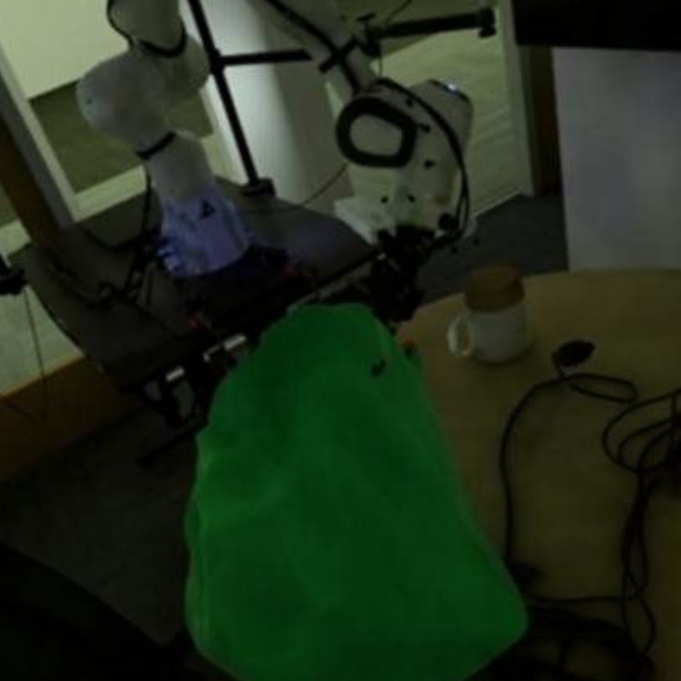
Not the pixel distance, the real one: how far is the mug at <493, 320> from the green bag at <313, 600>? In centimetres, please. 60.7 cm
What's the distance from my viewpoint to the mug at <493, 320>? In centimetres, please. 105.7 cm
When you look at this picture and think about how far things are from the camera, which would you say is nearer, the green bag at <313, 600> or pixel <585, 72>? the green bag at <313, 600>
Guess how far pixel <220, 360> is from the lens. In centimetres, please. 137.1 cm
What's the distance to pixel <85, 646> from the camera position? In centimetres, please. 76.1 cm
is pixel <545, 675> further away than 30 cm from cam yes
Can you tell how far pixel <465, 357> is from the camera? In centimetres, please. 109.2 cm
